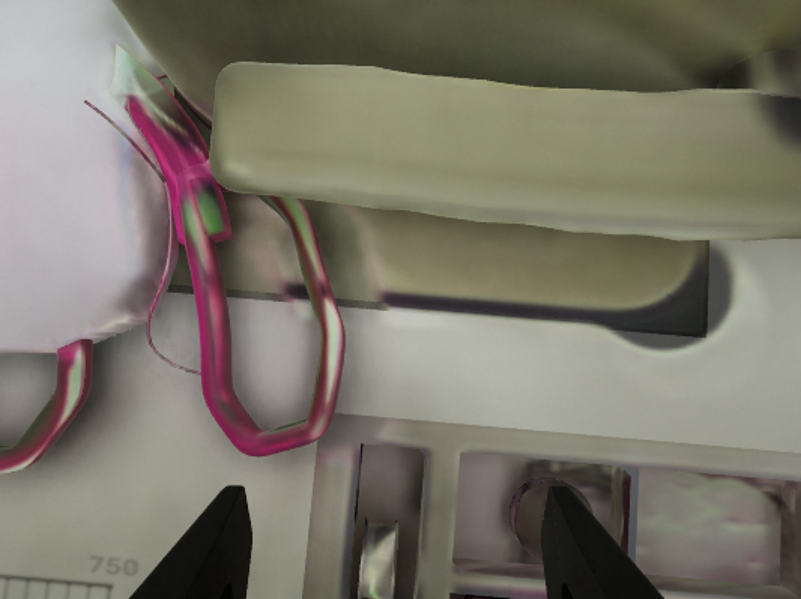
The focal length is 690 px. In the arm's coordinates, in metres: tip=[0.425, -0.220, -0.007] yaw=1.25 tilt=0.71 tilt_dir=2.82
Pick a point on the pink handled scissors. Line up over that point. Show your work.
Pink handled scissors: at (167, 135)
Where the gripper would land: (395, 464)
Error right in the image ≈ -0.056 m
Error up in the image ≈ 0.082 m
Image right, in the arm's axes = (cos(yaw), sin(yaw)) = (cos(1.25), sin(1.25)) = (0.315, 0.949)
Image up, in the arm's axes = (-sin(yaw), cos(yaw)) = (-0.949, 0.315)
Move = error right * image right + error up * image up = -0.056 * (0.315, 0.949) + 0.082 * (-0.949, 0.315) = (-0.095, -0.027) m
Target = tip + move = (0.425, -0.220) + (-0.095, -0.027) = (0.330, -0.247) m
Distance to move = sqrt((-0.095)^2 + (-0.027)^2) = 0.099 m
Already lined up (within 0.02 m)? 0.099 >= 0.02, so no
